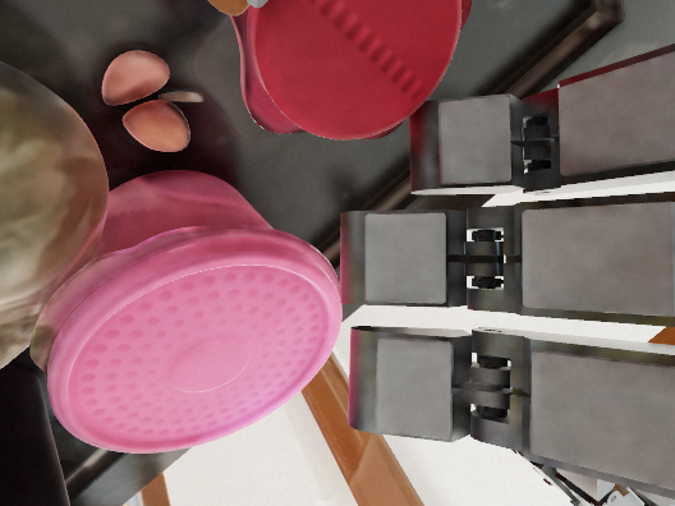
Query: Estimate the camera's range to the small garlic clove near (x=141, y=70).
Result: 7.7in.
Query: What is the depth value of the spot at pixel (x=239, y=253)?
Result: 7.0in.
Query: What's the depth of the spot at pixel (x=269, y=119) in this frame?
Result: 6.3in.
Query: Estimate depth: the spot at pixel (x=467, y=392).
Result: 5.7in.
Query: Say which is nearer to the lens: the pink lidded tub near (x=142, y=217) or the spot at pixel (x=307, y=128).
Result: The spot at pixel (x=307, y=128).
